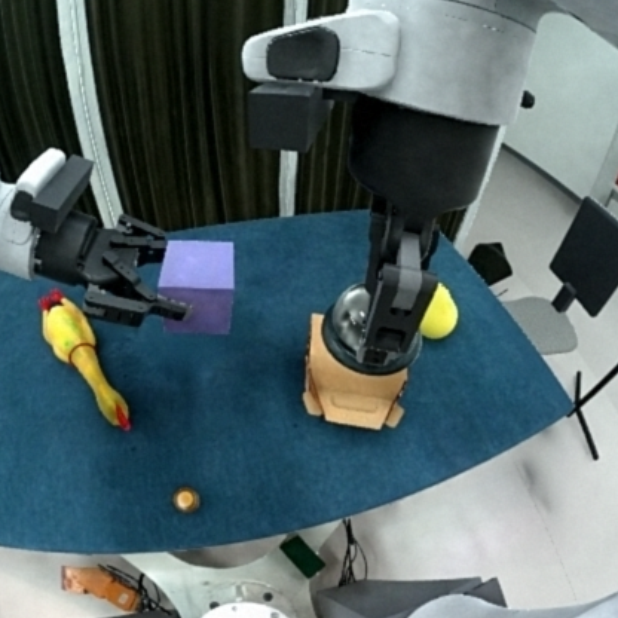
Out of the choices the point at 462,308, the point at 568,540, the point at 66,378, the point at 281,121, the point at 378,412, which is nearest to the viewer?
the point at 281,121

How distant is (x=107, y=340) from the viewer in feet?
1.658

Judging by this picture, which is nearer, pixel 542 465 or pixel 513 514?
pixel 513 514

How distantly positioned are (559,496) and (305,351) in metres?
1.272

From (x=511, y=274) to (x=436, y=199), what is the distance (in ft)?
6.705

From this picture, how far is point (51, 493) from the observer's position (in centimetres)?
32.6

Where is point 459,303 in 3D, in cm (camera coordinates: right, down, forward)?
(28.5, -0.8, 62.0)

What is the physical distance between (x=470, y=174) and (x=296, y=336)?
1.405 feet

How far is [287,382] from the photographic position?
48.7 centimetres

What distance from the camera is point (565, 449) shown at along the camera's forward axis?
1116 mm

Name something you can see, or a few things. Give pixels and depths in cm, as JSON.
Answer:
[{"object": "yellow rubber chicken", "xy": [76, 333], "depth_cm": 44.4}, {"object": "purple cube block", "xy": [198, 285], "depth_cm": 31.3}]

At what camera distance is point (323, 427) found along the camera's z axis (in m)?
0.444

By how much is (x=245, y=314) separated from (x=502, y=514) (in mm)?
1139

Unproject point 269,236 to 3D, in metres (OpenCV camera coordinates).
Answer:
(-0.082, -0.151, 0.719)

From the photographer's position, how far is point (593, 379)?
1.358 m

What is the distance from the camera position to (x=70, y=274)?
10.65 inches

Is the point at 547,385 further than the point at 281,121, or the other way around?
the point at 547,385

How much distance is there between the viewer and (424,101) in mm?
112
